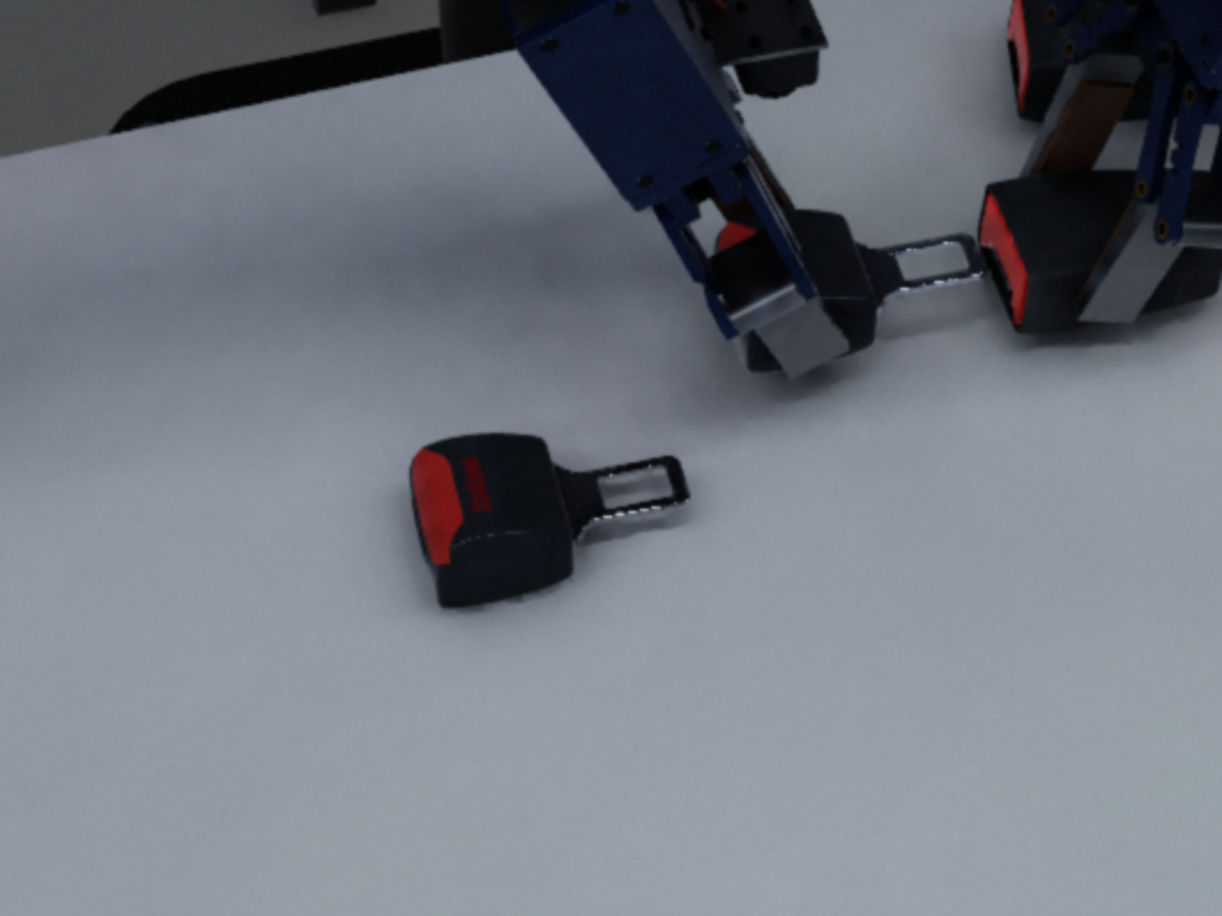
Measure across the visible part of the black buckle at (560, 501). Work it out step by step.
Actual size ~ 8.9 cm
Edge pixels: (416, 531), (685, 477)
Size in pixels = sqrt((685 - 416)**2 + (531 - 477)**2) = 274 px
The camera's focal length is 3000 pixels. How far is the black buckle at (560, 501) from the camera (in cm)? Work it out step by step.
Depth = focal length * actual size / size in pixels = 3000 * 8.9 / 274 = 97.4 cm
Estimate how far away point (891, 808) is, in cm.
90.2
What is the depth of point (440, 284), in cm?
104.8
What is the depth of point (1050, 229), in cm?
100.7
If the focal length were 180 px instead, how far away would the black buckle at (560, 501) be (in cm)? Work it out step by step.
Depth = focal length * actual size / size in pixels = 180 * 8.9 / 274 = 5.8 cm
